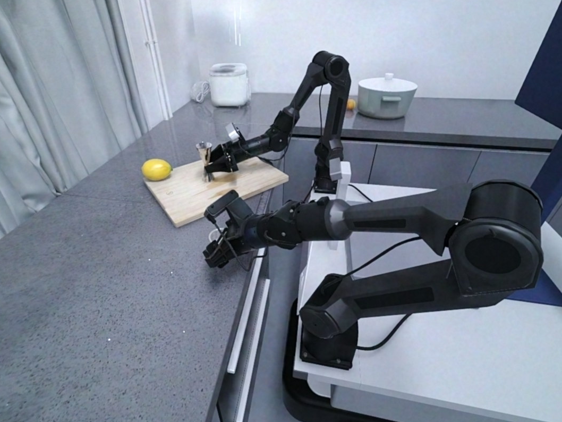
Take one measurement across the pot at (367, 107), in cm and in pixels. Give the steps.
Actual size ~ 12.7 cm
Edge pixels: (385, 118), (387, 91)
Apparent size = sqrt((387 - 385)**2 + (118 - 91)**2) = 27 px
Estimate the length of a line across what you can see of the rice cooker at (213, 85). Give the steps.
Actual size ~ 32.7 cm
Edge pixels: (193, 85), (250, 85)
Apparent size = 250 - 193 = 57 px
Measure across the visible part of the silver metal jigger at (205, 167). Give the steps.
Actual size ~ 12.0 cm
Edge pixels: (203, 142), (207, 182)
Apparent size = sqrt((207 - 203)**2 + (182 - 142)**2) = 40 px
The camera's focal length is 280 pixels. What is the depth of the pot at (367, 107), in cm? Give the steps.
Distance from the camera = focal length * actual size / apparent size = 280 * 12.7 / 27 = 131.7 cm
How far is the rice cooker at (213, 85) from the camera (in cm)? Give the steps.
Distance from the camera = focal length * actual size / apparent size = 280 * 32.7 / 57 = 160.6 cm
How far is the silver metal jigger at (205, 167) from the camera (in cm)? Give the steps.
Distance from the camera = focal length * actual size / apparent size = 280 * 12.0 / 40 = 84.0 cm
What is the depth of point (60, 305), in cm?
54.0
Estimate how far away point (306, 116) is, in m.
1.40
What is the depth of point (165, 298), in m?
0.55
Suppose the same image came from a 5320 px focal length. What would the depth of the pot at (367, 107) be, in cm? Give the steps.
Distance from the camera = focal length * actual size / apparent size = 5320 * 12.7 / 27 = 2502.4 cm
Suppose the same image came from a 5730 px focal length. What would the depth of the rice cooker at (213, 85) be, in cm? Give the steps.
Distance from the camera = focal length * actual size / apparent size = 5730 * 32.7 / 57 = 3287.2 cm
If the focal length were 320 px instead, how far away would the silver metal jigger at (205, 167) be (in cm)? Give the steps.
Distance from the camera = focal length * actual size / apparent size = 320 * 12.0 / 40 = 96.0 cm
